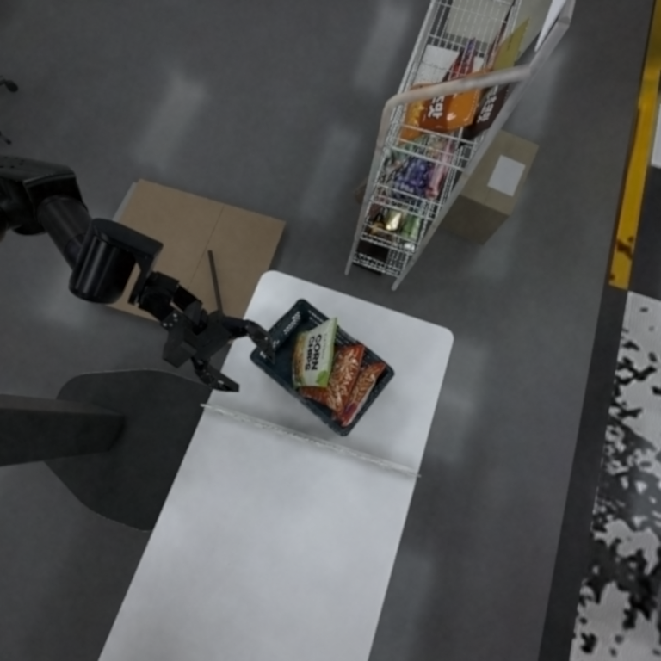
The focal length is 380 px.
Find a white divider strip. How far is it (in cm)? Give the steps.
Location: (330, 446)
Opposite edges: (202, 404), (420, 475)
Size in pixels = sqrt((420 - 202)**2 + (475 - 404)**2) = 229 px
Actual size ~ 59.7 cm
Distance = focal length * actual size / size in pixels = 380 * 59.7 / 229 = 99.1 cm
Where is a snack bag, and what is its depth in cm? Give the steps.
Location: (355, 397)
Opposite edges: (340, 420), (374, 364)
Size in pixels = sqrt((374 - 340)**2 + (420 - 364)**2) = 66 px
Actual size ~ 15.6 cm
Distance = focal length * actual size / size in pixels = 380 * 15.6 / 66 = 89.8 cm
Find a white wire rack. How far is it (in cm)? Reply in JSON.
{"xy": [551, 41], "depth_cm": 68.2}
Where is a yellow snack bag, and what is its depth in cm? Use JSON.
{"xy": [503, 58], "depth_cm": 95.9}
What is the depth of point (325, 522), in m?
0.974
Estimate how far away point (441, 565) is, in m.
1.631
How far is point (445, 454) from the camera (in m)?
1.745
